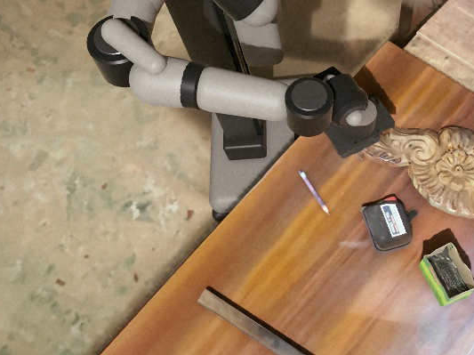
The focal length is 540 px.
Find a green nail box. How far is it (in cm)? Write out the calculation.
Position in the image: (445, 298)
Opposite edges: (434, 250), (461, 299)
Size in the image = √((461 - 434)² + (299 - 250)²) = 56 px
Physical size ≈ 9.2 cm
Distance = focal length × physical size / size in the image = 540 × 9.2 / 56 = 88.7 cm
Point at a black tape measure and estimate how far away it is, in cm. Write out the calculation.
Position in the image: (390, 225)
Opposite edges: (384, 199), (401, 248)
Size in the image = √((401 - 384)² + (248 - 199)²) = 52 px
Physical size ≈ 8.9 cm
Distance = focal length × physical size / size in the image = 540 × 8.9 / 52 = 92.4 cm
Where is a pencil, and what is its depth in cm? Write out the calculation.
Position in the image: (314, 193)
Opposite edges: (299, 170), (329, 215)
Size in the image = √((329 - 299)² + (215 - 170)²) = 54 px
Physical size ≈ 9.9 cm
Distance = focal length × physical size / size in the image = 540 × 9.9 / 54 = 99.0 cm
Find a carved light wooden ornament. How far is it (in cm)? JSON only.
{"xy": [469, 160], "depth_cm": 93.5}
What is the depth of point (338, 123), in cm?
75.1
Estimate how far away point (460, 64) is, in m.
1.071
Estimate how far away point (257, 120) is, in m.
1.591
